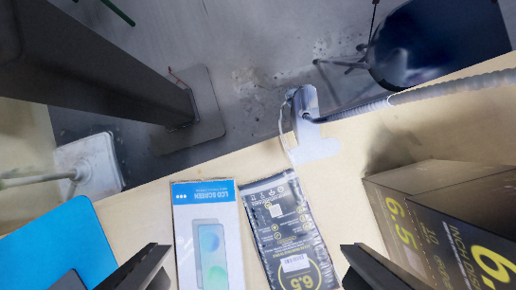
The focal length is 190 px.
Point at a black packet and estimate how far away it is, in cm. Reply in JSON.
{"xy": [291, 276], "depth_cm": 26.5}
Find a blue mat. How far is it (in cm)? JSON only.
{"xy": [28, 250], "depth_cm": 32.5}
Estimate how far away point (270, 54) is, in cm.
106.0
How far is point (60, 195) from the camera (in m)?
1.128
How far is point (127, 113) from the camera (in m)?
0.662
